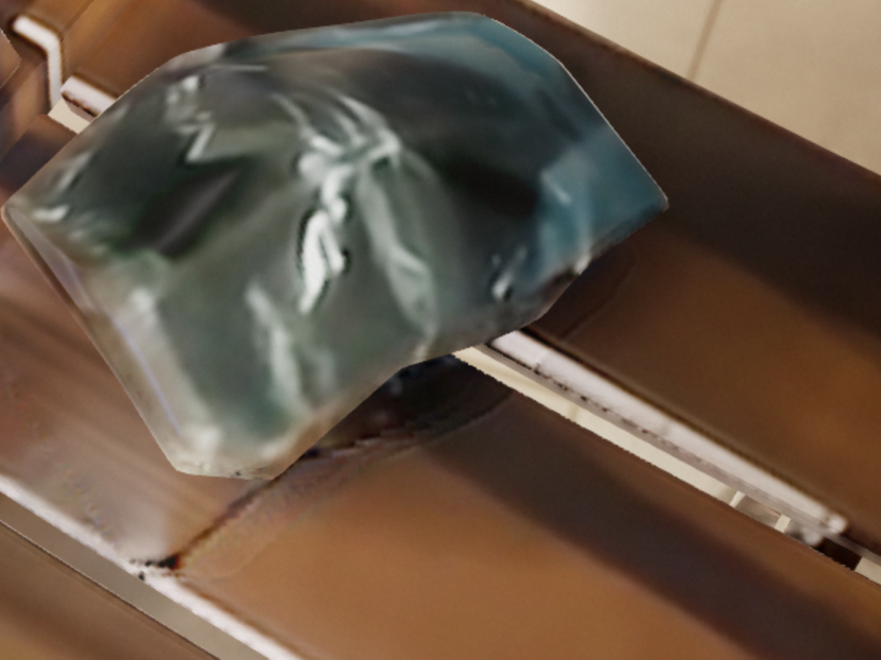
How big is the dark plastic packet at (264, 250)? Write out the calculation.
Physical size ~ 19.4 cm
Opposite edges: (105, 360), (550, 54)
Apparent size = sqrt((550 - 105)**2 + (360 - 54)**2) = 540 px
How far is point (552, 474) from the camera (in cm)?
67.4
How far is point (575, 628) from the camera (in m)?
0.656
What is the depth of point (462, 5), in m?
0.736
